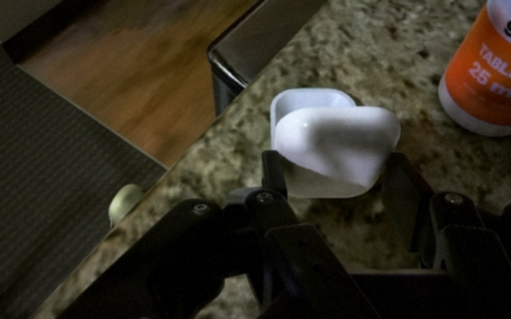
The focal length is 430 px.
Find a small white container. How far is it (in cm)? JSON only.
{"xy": [334, 144], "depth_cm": 14.8}
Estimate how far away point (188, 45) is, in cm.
156.6
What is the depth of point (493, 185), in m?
0.217
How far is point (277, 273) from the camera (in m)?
0.101
